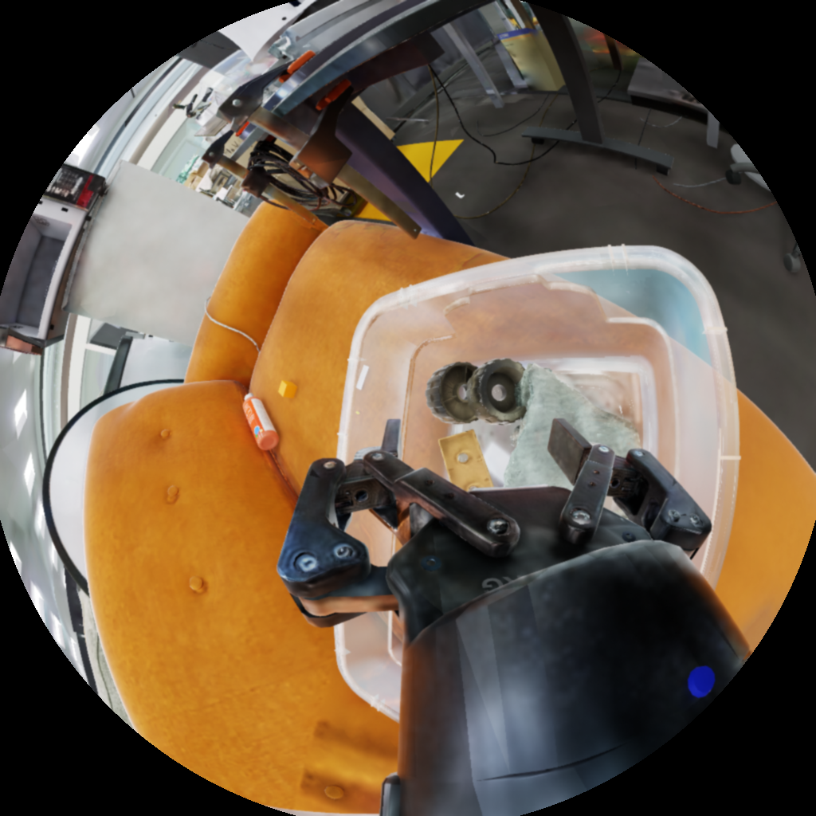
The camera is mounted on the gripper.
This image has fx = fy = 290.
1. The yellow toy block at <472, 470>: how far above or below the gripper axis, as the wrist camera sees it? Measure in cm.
9.0 centimeters down relative to the gripper axis.
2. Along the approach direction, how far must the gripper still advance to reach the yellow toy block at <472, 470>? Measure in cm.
8.9 centimeters forward.
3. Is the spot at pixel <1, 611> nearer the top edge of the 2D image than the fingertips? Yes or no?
No.
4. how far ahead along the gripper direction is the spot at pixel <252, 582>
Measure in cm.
Approximately 4.4 centimeters.
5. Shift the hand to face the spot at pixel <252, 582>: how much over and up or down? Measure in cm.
Adjust 25.6 centimeters left and 26.8 centimeters down.
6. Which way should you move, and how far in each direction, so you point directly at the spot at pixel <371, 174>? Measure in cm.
Move 10.3 centimeters left and 28.0 centimeters up.
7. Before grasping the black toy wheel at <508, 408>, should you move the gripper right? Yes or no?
yes
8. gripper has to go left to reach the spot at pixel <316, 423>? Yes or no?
yes
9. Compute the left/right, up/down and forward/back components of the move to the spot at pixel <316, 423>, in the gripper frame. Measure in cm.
You'd move 20.7 centimeters left, 13.3 centimeters down and 29.1 centimeters forward.
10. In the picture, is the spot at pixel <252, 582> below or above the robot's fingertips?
The spot at pixel <252, 582> appears below the robot's fingertips in the picture.
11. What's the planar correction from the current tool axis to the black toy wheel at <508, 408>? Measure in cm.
It's 5.2 centimeters right and 2.5 centimeters down.
